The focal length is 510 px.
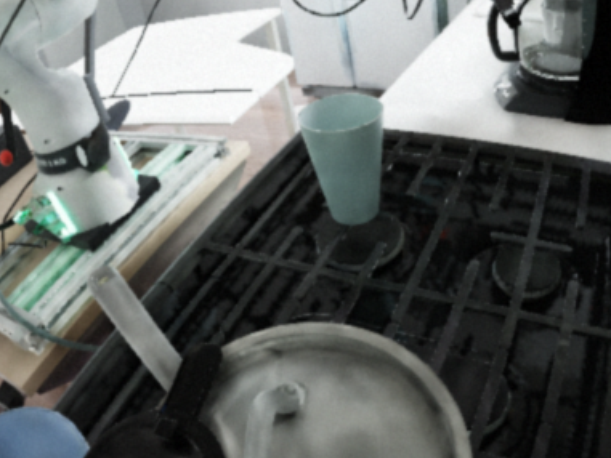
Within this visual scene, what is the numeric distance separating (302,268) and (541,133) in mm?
456

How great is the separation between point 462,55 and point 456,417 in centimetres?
94.3

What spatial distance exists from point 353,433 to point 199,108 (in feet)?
3.74

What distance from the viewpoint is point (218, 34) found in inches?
72.58

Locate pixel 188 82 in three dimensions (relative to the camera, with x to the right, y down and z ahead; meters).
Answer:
(-0.350, -0.440, 1.453)

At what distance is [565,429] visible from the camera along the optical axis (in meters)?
0.39

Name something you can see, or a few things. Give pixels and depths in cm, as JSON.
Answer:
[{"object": "stove grate", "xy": [222, 221], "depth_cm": 61.9}, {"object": "silver pot lid", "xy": [364, 431], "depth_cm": 25.0}]

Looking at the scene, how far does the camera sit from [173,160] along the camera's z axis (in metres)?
0.92

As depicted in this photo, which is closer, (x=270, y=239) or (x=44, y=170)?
(x=270, y=239)

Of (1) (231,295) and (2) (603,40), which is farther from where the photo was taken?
(2) (603,40)

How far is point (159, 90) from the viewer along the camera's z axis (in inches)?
57.36

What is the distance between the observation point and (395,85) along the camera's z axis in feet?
3.07

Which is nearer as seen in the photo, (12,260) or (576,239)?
(576,239)

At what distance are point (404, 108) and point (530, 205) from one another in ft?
1.06

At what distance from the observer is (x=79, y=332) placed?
67.5 cm

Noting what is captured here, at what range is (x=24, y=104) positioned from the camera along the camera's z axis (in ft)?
2.02

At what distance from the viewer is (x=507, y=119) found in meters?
0.77

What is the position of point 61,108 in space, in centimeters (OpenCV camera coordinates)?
(-33.9, -17.3, 64.1)
